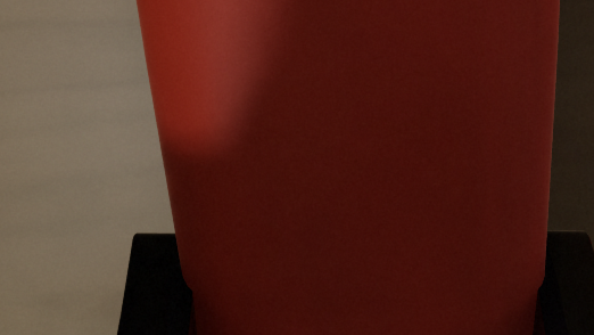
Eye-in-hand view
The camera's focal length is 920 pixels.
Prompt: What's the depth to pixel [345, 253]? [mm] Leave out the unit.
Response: 90

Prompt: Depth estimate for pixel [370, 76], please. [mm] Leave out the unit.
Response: 82

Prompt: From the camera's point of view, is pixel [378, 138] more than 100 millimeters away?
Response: no

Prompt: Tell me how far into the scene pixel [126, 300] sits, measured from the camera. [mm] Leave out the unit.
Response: 94

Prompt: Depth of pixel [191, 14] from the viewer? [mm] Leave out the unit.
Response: 81

